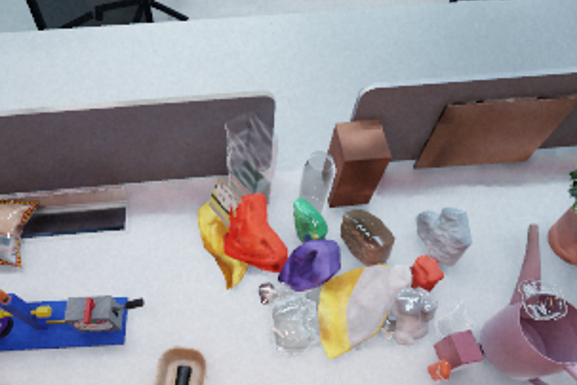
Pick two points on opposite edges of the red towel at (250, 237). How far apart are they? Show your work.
Physical size ≈ 17.3 cm
Endpoints: (238, 208), (264, 270)
Apparent size = √((264 − 238)² + (270 − 208)²) = 67 px
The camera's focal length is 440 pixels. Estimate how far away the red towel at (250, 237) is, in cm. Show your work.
Depth = focal length × physical size ÷ apparent size = 440 × 17.3 ÷ 67 = 113.6 cm
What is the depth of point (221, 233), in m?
1.156
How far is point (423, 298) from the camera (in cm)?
100.9
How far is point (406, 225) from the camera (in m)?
1.200
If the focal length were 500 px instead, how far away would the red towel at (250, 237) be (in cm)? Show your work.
Depth = focal length × physical size ÷ apparent size = 500 × 17.3 ÷ 67 = 129.1 cm
